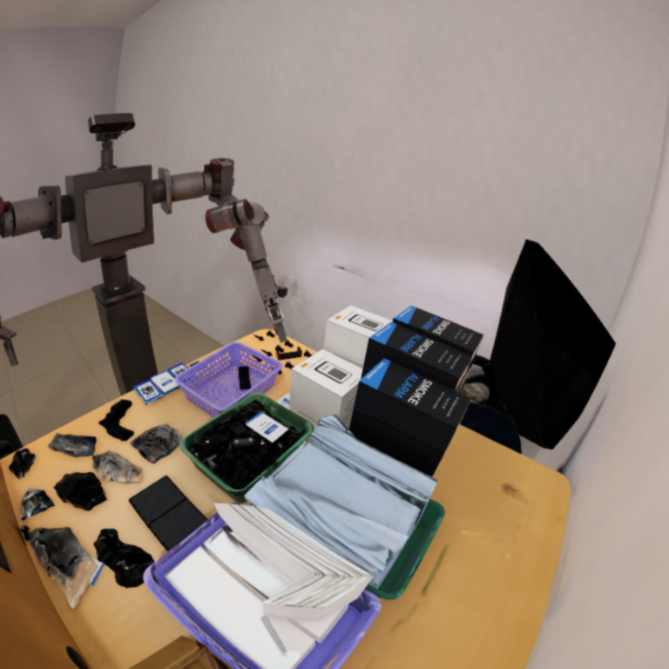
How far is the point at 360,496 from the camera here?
0.497 metres

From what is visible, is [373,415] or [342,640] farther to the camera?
[373,415]

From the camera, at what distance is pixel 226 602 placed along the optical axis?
14.12 inches

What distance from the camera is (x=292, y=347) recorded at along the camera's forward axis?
3.474 feet

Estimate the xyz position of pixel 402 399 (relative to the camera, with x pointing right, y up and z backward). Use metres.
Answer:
(0.109, -0.104, -0.524)

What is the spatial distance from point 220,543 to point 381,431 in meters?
0.333

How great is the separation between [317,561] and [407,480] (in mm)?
214

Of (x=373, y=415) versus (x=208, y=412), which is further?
(x=208, y=412)

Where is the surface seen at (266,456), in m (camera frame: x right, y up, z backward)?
(-0.129, -0.234, -0.605)

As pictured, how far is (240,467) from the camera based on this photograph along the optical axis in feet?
1.880

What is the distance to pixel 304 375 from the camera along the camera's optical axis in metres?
0.695

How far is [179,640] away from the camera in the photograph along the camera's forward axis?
283mm

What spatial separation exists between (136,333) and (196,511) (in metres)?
0.822

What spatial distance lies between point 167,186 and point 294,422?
87.3cm

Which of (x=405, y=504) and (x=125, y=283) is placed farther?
(x=125, y=283)

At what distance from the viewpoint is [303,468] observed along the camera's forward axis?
535mm

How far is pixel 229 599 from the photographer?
36.3 cm
